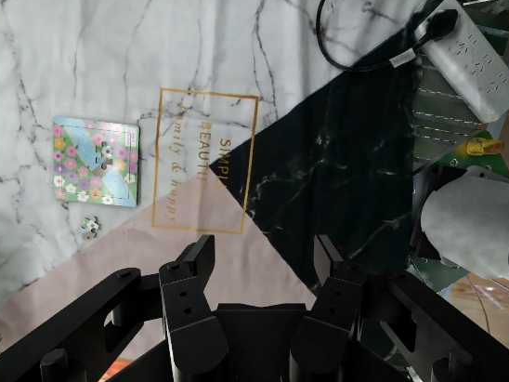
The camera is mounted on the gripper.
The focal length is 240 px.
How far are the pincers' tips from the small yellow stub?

44.6 centimeters.

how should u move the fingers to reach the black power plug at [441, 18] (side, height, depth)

27.0 centimeters right, 26.0 centimeters up, 24.6 centimeters forward.

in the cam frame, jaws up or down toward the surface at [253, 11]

Up.

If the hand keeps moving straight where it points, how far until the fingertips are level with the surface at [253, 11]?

28.6 centimeters.

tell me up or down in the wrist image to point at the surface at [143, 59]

Up.

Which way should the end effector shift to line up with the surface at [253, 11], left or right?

Left.

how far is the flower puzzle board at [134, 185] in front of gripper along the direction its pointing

28.4 centimeters.

